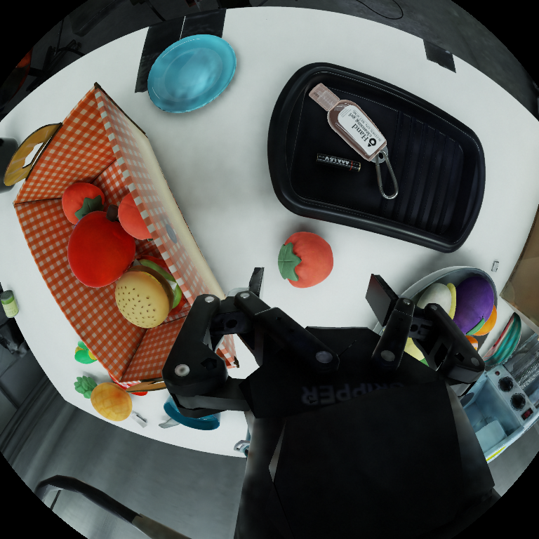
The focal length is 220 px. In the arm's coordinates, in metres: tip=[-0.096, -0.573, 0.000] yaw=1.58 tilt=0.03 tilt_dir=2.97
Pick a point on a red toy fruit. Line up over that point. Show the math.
Red toy fruit: at (297, 255)
Spot straight below the gripper: (312, 265)
Error right in the picture: about -0.013 m
Error up in the picture: about 0.005 m
Picture right, in the arm's axes = (cos(yaw), sin(yaw)) = (cos(1.58), sin(1.58)) = (-0.009, 1.000)
Picture up, in the arm's axes = (-sin(yaw), cos(yaw)) = (-1.000, -0.009)
Move = error right * picture right + error up * picture up = -0.013 * (-0.009, 1.000) + 0.005 * (-1.000, -0.009) = (-0.005, -0.013) m
Target = tip + move = (-0.096, -0.573) + (-0.005, -0.013) = (-0.101, -0.586) m
Distance to move = sqrt((-0.005)^2 + (-0.013)^2) = 0.014 m
Lined up to begin with (within 0.02 m)? 0.014 < 0.02, so yes
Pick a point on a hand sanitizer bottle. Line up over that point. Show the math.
Hand sanitizer bottle: at (346, 111)
Spot straight below the gripper: (312, 265)
Error right in the picture: about 0.025 m
Error up in the picture: about 0.143 m
Picture right, in the arm's axes = (cos(yaw), sin(yaw)) = (cos(1.58), sin(1.58)) = (-0.009, 1.000)
Picture up, in the arm's axes = (-sin(yaw), cos(yaw)) = (-1.000, -0.009)
Move = error right * picture right + error up * picture up = 0.025 * (-0.009, 1.000) + 0.143 * (-1.000, -0.009) = (-0.143, 0.024) m
Target = tip + move = (-0.096, -0.573) + (-0.143, 0.024) = (-0.239, -0.549) m
Distance to move = sqrt((-0.143)^2 + 0.024^2) = 0.145 m
Lined up to begin with (within 0.02 m)? 0.145 >= 0.02, so no
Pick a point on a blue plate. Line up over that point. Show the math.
Blue plate: at (208, 75)
Spot straight below the gripper: (312, 265)
Error right in the picture: about -0.109 m
Error up in the picture: about 0.186 m
Picture right, in the arm's axes = (cos(yaw), sin(yaw)) = (cos(1.58), sin(1.58)) = (-0.009, 1.000)
Picture up, in the arm's axes = (-sin(yaw), cos(yaw)) = (-1.000, -0.009)
Move = error right * picture right + error up * picture up = -0.109 * (-0.009, 1.000) + 0.186 * (-1.000, -0.009) = (-0.185, -0.111) m
Target = tip + move = (-0.096, -0.573) + (-0.185, -0.111) = (-0.281, -0.684) m
Distance to move = sqrt((-0.185)^2 + (-0.111)^2) = 0.216 m
Lined up to begin with (within 0.02 m)? 0.216 >= 0.02, so no
